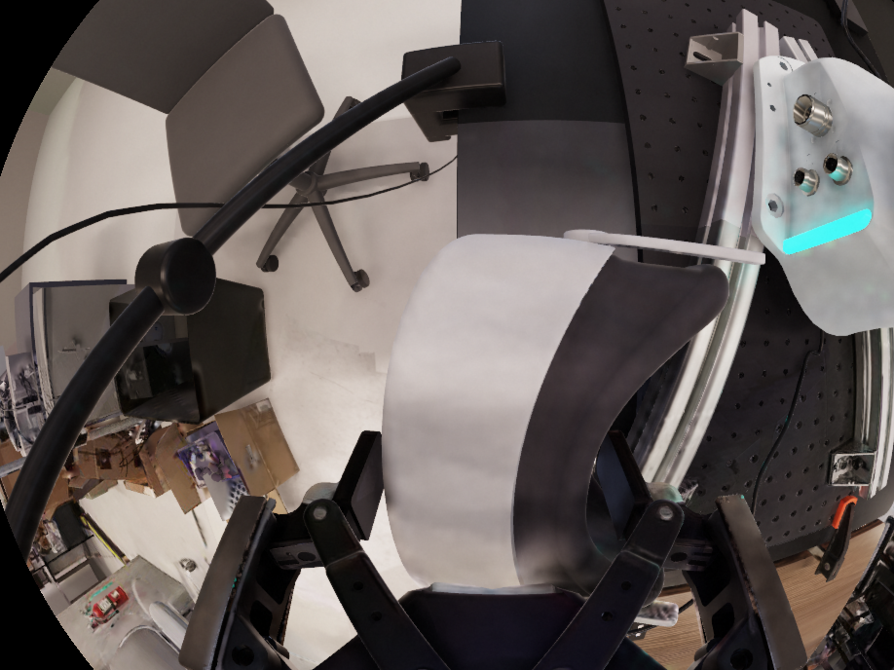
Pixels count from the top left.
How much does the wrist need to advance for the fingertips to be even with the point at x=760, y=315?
10.5 cm.
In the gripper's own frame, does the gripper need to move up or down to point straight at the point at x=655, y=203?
Up.
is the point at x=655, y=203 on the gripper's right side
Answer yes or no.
Yes.
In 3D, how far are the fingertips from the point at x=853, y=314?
23.4 cm.
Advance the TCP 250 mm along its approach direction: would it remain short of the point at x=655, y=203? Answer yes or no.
No.
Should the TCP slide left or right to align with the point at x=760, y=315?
Right.
